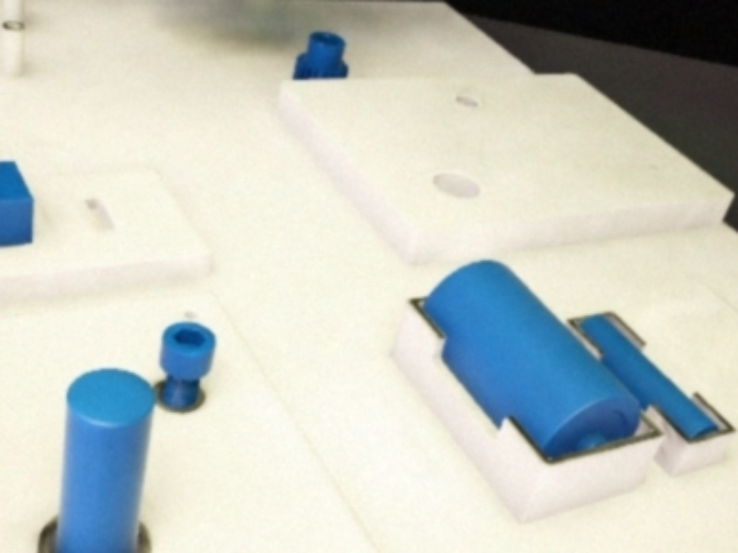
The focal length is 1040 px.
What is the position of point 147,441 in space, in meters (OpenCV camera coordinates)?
(-0.041, 0.031, 0.192)

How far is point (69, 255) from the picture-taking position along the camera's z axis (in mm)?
289

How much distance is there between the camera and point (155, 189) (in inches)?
12.85

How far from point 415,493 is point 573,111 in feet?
0.77

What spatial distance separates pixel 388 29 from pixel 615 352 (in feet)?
0.85

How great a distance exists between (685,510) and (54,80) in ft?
0.88

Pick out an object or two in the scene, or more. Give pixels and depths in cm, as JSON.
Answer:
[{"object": "small blue fastener", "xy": [191, 348], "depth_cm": 23.9}, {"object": "thin blue cylinder", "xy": [662, 390], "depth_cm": 28.8}, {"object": "large blue cylinder", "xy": [546, 363], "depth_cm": 25.7}, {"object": "blue peg", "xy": [105, 496], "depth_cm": 19.3}]

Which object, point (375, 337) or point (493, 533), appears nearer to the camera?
point (493, 533)

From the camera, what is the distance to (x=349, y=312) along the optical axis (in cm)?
31.0

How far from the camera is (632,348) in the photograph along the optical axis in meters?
0.30

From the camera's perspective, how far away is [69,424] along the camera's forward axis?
7.34 inches

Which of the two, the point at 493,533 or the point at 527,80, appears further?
the point at 527,80

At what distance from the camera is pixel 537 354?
25.9 centimetres

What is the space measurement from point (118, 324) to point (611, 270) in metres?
0.18

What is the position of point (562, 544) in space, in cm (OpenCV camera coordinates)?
(4.7, 6.5, 25.1)

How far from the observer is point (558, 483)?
0.25 metres

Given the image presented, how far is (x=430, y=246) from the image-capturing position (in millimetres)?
337

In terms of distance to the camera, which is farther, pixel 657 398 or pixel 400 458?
pixel 657 398
